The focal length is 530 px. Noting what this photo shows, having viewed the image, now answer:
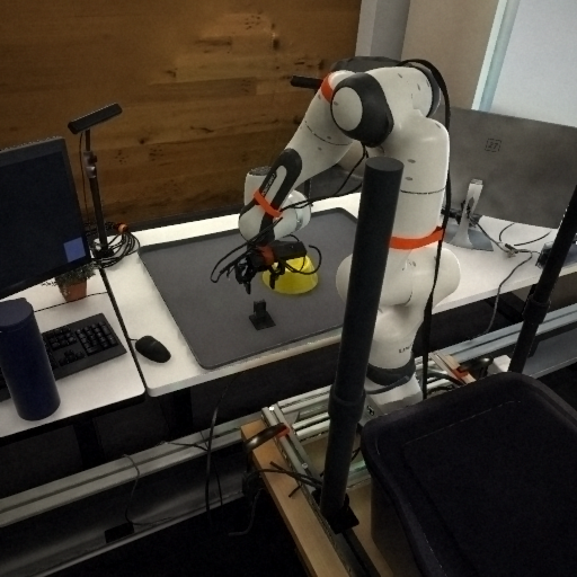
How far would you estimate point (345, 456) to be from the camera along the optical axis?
0.88 metres

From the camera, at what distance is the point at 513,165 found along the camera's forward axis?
1.76 metres

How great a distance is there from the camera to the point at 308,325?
1496mm

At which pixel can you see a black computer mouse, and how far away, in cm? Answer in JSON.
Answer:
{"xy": [154, 353], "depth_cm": 133.8}

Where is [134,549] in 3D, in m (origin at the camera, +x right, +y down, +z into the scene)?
(-0.495, 0.840, 1.698)

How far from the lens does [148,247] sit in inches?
69.08

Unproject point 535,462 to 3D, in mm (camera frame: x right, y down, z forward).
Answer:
(412, 290, 879)

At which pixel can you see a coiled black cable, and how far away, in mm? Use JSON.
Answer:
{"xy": [108, 227], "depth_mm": 1830}

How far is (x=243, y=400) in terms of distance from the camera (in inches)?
87.82

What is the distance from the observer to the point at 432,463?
868 millimetres

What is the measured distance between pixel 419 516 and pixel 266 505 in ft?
3.81

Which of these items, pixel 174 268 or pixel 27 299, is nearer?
pixel 27 299

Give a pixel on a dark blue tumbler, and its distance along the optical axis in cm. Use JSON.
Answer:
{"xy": [33, 385], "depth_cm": 110.3}

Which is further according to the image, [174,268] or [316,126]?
[174,268]

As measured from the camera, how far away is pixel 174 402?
72.43 inches

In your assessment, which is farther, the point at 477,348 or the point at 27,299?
the point at 477,348

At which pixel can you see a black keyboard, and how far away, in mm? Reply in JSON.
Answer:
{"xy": [67, 360], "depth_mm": 1291}

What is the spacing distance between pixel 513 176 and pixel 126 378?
1386mm

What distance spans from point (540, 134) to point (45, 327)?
1596 millimetres

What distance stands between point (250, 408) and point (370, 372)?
117.4cm

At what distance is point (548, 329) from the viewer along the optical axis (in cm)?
176.7

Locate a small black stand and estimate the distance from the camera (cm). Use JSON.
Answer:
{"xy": [257, 319], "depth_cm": 149.5}
